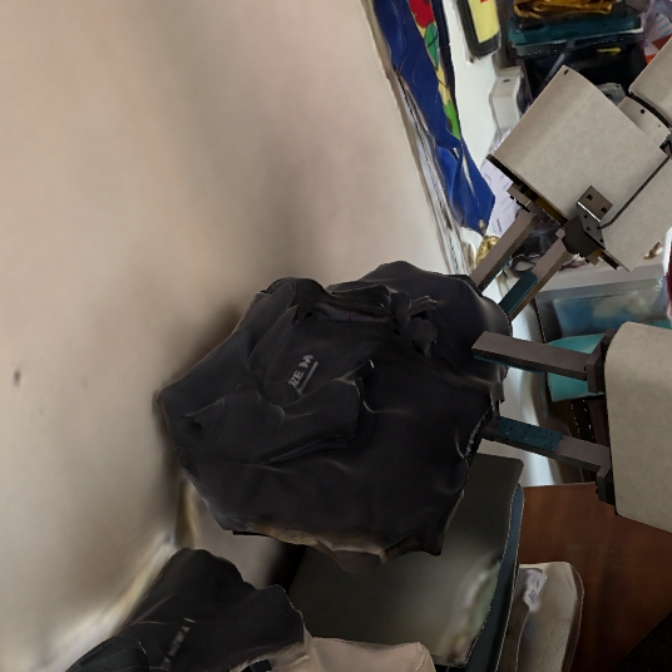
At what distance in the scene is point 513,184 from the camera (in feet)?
3.417

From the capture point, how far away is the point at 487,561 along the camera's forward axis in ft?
3.150

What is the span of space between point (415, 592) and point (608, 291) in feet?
3.062

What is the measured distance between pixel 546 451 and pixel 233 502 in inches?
9.41

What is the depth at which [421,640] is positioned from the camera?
89.9 centimetres

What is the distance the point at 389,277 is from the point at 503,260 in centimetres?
9.7

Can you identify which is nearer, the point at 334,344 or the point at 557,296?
the point at 334,344

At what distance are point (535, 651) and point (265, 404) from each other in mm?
307

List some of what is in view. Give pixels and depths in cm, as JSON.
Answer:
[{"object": "black crumpled clothing", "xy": [288, 458], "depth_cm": 86.8}]

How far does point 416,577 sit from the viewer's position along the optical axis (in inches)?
37.50

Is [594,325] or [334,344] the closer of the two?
[334,344]

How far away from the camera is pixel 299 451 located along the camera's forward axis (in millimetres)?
870

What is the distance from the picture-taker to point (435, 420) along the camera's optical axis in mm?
865

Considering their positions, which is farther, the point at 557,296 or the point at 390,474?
the point at 557,296

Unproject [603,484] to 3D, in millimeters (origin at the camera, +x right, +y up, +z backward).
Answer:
(185, -103, -897)

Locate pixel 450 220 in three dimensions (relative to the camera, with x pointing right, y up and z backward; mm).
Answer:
(132, 133, -1494)

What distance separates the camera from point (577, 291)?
5.887ft

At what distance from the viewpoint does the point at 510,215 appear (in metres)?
1.799
